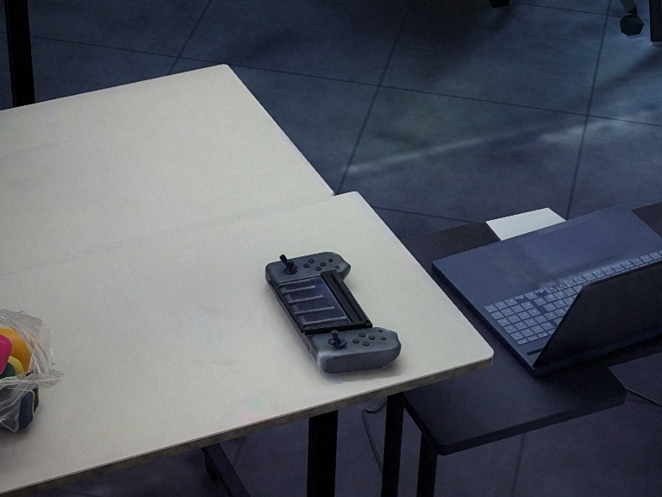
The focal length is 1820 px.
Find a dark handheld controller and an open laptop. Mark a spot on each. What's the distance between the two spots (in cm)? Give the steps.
Dark handheld controller: at (315, 294), depth ≈ 241.2 cm
Open laptop: at (615, 282), depth ≈ 242.6 cm
Difference across the image ≈ 40.0 cm
Depth difference = 242.6 - 241.2 = 1.4 cm
Distance = √(difference across the image² + depth difference²) = √(40.0² + 1.4²) = 40.0 cm
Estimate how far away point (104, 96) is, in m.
2.854
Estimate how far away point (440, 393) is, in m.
2.548
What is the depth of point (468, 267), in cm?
275.5
